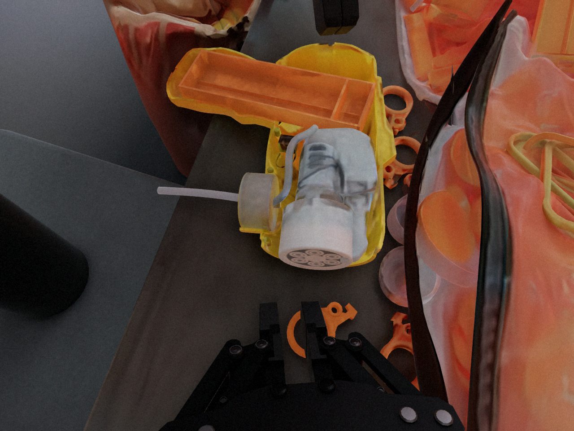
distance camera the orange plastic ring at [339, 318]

191 millimetres.

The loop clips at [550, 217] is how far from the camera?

133 millimetres.

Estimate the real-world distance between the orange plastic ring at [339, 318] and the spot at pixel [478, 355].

78 millimetres.

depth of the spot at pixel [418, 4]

250 millimetres.

